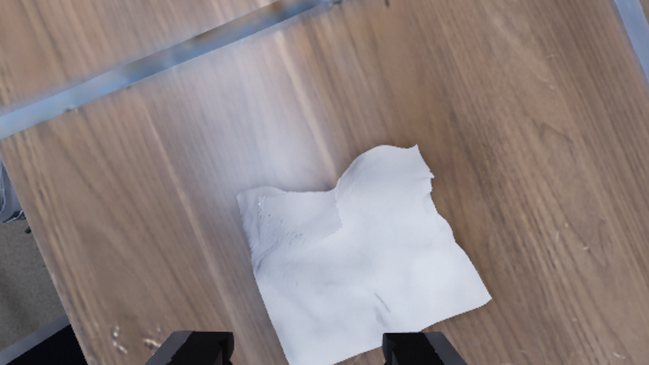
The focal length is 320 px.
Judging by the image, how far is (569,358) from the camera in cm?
24.7

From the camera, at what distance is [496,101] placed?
23.8 cm

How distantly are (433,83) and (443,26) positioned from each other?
0.04 metres

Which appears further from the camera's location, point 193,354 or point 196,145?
point 196,145

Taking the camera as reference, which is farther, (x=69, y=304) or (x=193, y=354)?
(x=69, y=304)

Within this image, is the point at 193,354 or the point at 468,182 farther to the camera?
the point at 468,182

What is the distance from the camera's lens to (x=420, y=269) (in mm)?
236

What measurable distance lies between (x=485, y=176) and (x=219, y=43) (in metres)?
0.22

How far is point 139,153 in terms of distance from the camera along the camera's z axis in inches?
9.04

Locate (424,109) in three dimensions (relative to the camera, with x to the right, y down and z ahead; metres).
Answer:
(0.073, -0.053, 0.236)

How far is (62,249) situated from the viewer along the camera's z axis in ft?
0.75

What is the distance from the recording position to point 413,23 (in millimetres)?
234

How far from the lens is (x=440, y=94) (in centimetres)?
23.6

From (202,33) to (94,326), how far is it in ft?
0.74

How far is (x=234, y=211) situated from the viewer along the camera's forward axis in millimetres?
234

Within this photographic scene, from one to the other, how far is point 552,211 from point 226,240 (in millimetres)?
239

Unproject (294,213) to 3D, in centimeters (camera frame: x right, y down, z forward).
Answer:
(-2.2, 2.1, 22.7)

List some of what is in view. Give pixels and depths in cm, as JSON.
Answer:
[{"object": "white tissue", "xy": [404, 253], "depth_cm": 23.6}]
